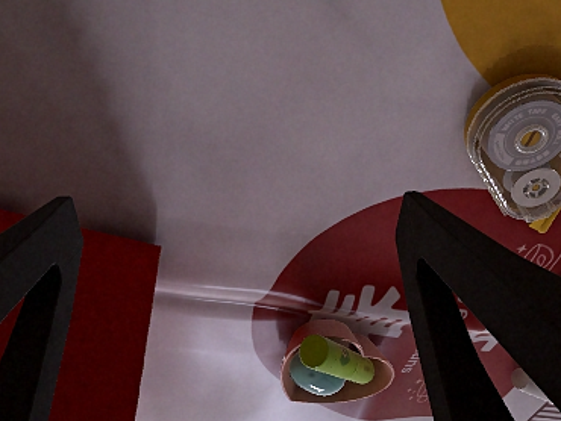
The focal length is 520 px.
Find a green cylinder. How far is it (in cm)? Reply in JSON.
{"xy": [319, 349], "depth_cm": 27.3}
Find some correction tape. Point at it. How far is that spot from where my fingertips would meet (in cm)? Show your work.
Where the fingertips would meet: at (239, 214), depth ≈ 11.6 cm
Correction tape: at (519, 161), depth ≈ 23.0 cm
Forward = object depth − fingertip depth = 23.0 − 11.6 = 11.4 cm
Right of the fingertips ≈ 12.2 cm
Down from the fingertips ≈ -1.2 cm
Straight-line distance = √(forward² + right² + down²) = √(11.4² + 12.2² + (-1.2)²) = 16.7 cm
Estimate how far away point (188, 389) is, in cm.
35.0
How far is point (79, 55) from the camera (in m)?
0.207
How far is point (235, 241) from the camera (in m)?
0.261
